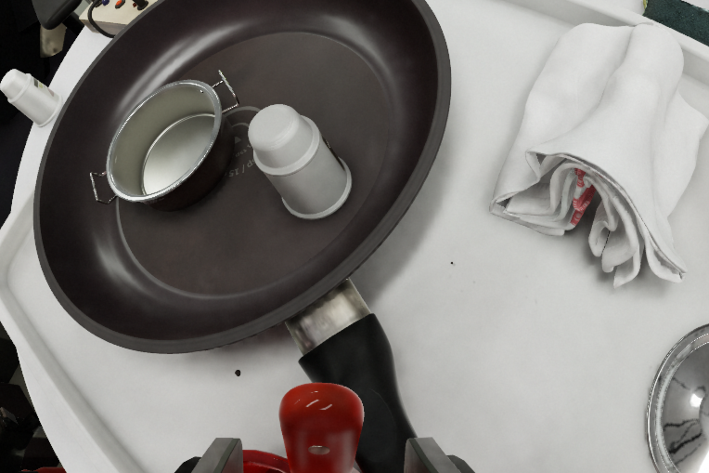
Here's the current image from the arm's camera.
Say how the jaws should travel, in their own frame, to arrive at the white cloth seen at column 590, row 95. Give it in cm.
16.2 centimeters right, 16.4 centimeters up, 10.4 centimeters forward
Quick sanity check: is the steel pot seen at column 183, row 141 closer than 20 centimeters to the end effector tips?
no
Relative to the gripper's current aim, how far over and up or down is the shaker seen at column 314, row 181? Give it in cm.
0.4 centimeters left, 10.8 centimeters up
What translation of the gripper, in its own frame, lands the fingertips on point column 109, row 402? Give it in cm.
14.9 centimeters left, 3.2 centimeters down, 17.8 centimeters forward
